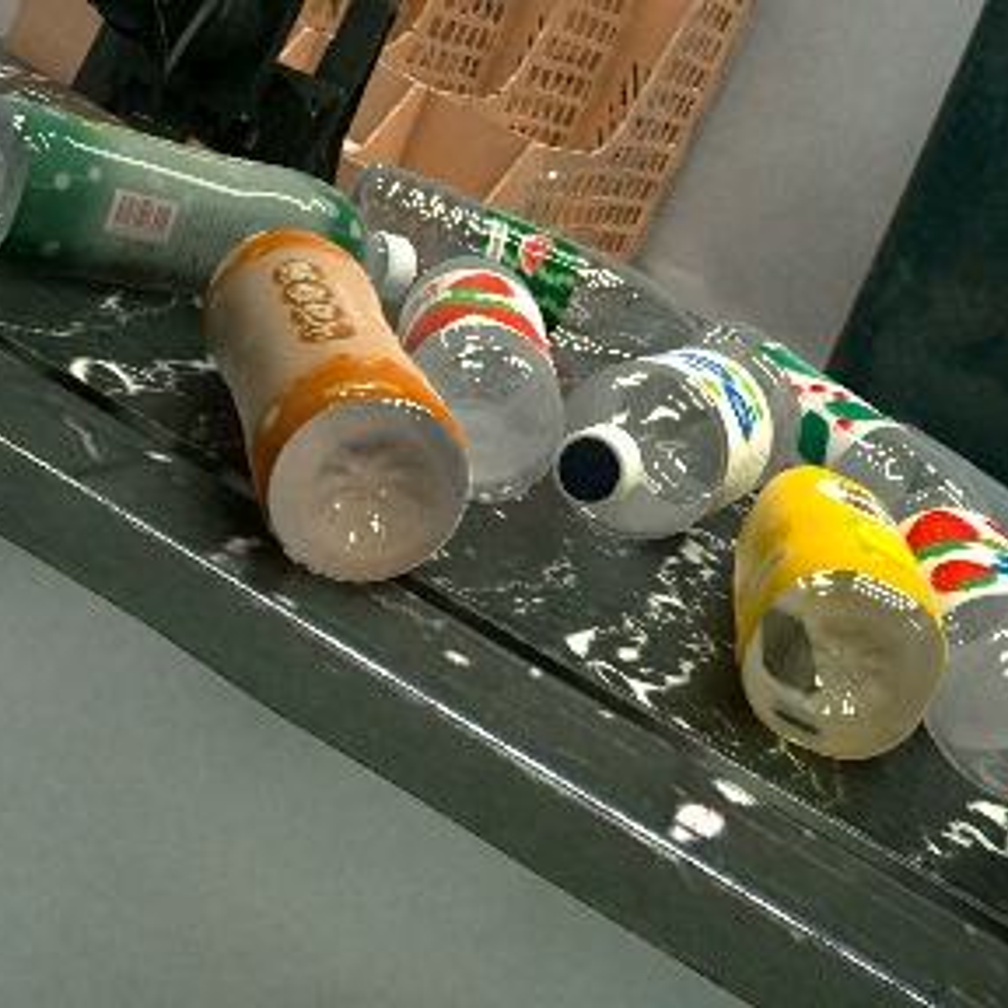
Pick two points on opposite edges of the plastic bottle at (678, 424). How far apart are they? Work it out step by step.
Real size ≈ 6.9 cm
Endpoints: (662, 354), (700, 517)
Size in the image = √((700 - 662)² + (517 - 354)²) = 167 px
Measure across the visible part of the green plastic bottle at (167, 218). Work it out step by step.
Real size ≈ 6.0 cm
Endpoints: (149, 286), (186, 147)
Size in the image = √((186 - 149)² + (286 - 147)²) = 144 px
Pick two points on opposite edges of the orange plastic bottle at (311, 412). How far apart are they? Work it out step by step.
Real size ≈ 6.0 cm
Endpoints: (245, 446), (412, 363)
Size in the image = √((412 - 245)² + (446 - 363)²) = 186 px
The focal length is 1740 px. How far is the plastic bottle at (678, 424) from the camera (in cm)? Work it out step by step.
Distance = focal length · real size / size in the image = 1740 · 6.9 / 167 = 71.9 cm
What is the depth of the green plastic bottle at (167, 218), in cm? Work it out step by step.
Distance = focal length · real size / size in the image = 1740 · 6.0 / 144 = 72.5 cm
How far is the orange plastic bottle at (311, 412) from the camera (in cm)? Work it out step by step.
Distance = focal length · real size / size in the image = 1740 · 6.0 / 186 = 56.1 cm
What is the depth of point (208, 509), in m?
0.565
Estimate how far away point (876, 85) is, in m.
1.217
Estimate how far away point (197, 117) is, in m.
0.816
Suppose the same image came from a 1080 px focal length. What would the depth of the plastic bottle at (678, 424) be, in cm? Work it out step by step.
Distance = focal length · real size / size in the image = 1080 · 6.9 / 167 = 44.6 cm
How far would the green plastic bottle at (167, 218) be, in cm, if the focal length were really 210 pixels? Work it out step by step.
Distance = focal length · real size / size in the image = 210 · 6.0 / 144 = 8.8 cm
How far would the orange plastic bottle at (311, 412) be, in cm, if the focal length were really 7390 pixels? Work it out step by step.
Distance = focal length · real size / size in the image = 7390 · 6.0 / 186 = 238.4 cm
